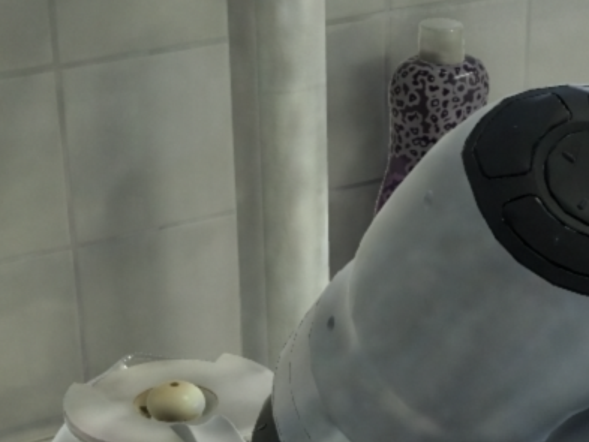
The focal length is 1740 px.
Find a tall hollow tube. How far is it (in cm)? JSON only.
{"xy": [278, 29], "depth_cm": 95.9}
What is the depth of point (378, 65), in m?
1.114
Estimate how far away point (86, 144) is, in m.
1.024
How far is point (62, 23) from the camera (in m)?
0.985
